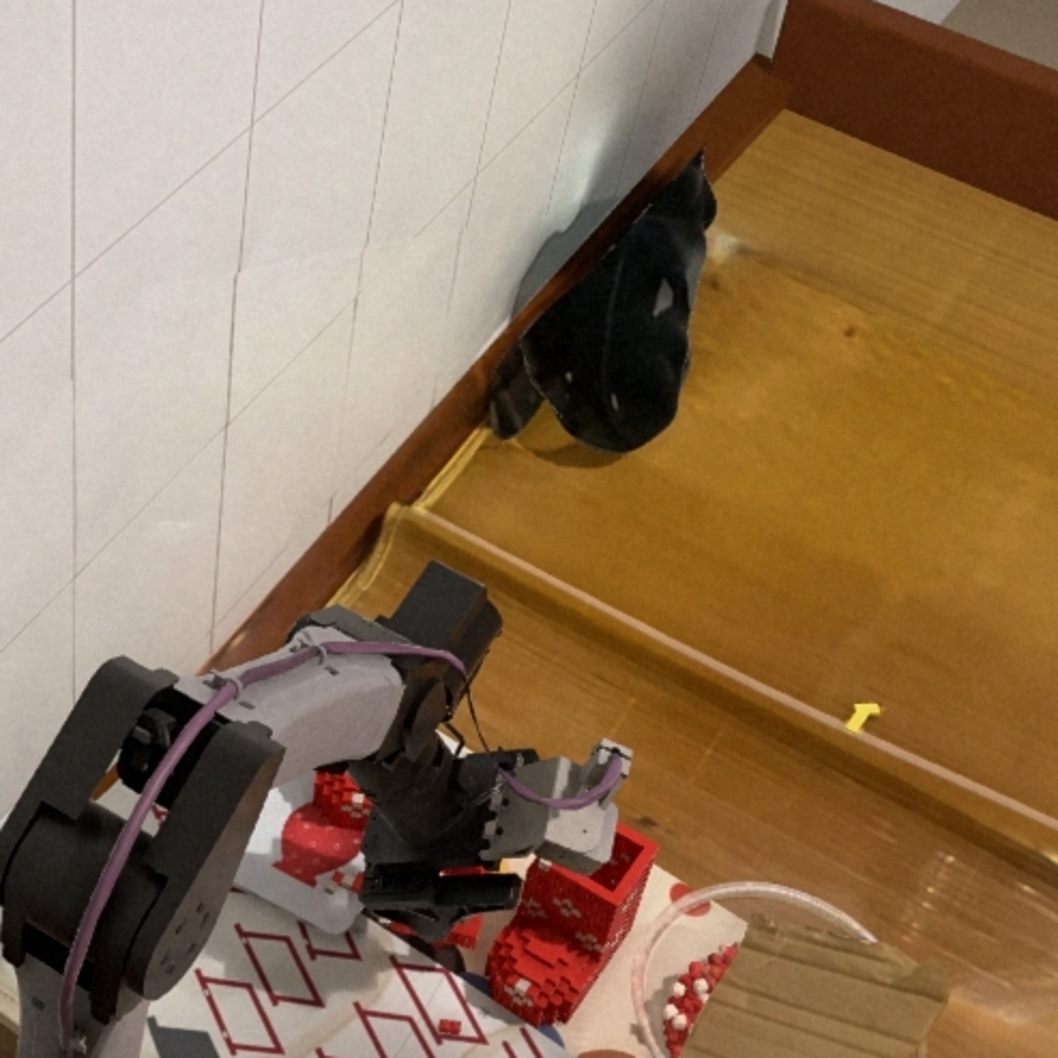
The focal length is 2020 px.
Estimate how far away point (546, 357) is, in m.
2.069
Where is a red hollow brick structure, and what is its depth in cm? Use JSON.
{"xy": [561, 943], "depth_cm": 128.4}
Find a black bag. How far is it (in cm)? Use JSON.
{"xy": [623, 398], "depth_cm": 208.5}
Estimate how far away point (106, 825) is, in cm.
89.9
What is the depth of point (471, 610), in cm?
116.8
